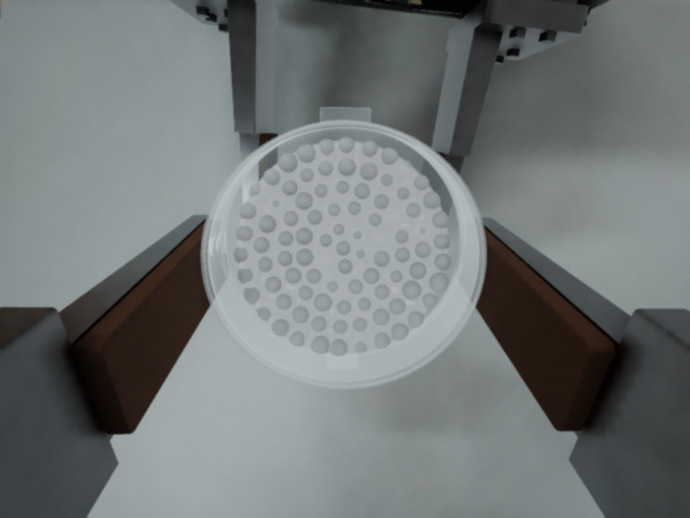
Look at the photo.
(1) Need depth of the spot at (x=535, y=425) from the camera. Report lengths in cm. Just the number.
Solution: 16.1
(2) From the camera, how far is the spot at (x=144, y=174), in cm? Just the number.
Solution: 15.4
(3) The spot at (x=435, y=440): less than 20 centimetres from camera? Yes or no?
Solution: yes
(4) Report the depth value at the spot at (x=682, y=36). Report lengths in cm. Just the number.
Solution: 15.9
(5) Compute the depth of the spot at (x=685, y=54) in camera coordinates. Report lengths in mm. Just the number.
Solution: 159
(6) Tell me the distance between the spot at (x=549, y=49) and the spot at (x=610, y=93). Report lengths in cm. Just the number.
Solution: 3.4
